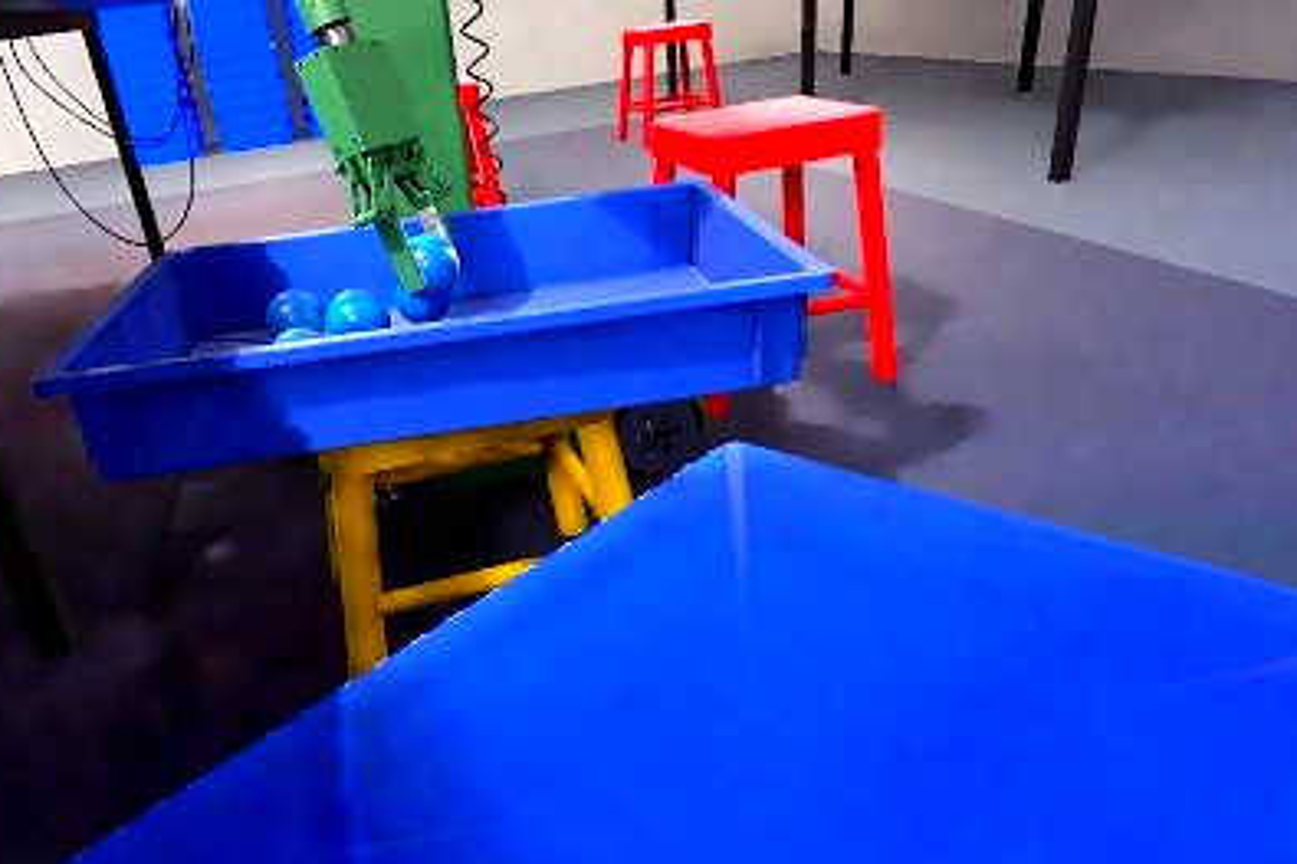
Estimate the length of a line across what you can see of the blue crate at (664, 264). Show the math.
True size ≈ 62.1 cm
Edge pixels: (30, 382), (830, 266)
Size in the image = √((830 - 30)² + (382 - 266)²) = 808 px
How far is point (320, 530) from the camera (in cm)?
141.4
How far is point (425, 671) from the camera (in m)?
0.535
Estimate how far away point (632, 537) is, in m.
0.635
